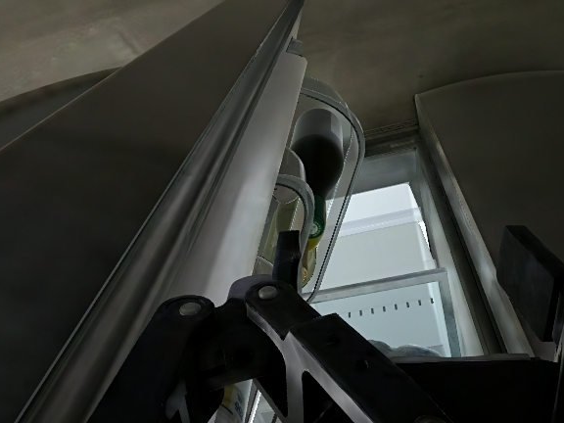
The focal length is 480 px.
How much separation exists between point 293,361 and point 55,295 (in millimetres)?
136

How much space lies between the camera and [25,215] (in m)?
0.235

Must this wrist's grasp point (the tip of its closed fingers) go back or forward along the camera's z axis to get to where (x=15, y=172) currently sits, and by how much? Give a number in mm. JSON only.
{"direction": "forward", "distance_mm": 92}

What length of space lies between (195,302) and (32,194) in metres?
0.170

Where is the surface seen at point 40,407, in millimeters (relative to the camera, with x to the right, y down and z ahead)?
(-78, 63, 162)

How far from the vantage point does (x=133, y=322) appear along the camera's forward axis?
7.85 inches

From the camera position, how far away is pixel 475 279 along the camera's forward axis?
75.1 centimetres

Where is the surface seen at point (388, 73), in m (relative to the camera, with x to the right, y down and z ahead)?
(0.293, -0.379, 1.302)

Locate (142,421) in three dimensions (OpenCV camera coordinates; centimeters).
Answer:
(-2.3, 3.5, 8.2)

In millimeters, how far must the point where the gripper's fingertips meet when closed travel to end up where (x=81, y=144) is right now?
215

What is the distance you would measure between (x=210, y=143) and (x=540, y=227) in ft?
1.739

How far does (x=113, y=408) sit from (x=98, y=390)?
9.6cm

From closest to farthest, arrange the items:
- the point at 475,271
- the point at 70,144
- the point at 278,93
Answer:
the point at 70,144 < the point at 278,93 < the point at 475,271

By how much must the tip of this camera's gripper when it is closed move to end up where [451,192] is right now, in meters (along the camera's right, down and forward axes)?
(0.277, -0.048, 0.706)

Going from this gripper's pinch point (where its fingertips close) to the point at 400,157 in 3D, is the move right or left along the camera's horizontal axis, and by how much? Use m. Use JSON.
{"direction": "right", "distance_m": 0.279}

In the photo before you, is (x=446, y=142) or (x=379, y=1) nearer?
(x=446, y=142)

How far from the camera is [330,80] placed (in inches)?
52.44

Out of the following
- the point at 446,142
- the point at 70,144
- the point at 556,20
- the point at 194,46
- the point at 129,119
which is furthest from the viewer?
the point at 556,20

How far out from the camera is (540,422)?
0.079 meters

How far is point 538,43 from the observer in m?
1.212

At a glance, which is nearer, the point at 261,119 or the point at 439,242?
the point at 261,119

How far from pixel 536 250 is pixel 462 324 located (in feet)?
2.357

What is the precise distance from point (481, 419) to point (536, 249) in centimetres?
7.4

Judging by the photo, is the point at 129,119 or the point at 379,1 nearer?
the point at 129,119

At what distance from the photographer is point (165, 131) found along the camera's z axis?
340 mm

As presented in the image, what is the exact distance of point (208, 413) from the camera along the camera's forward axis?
4.50 inches

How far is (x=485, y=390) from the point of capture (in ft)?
0.285
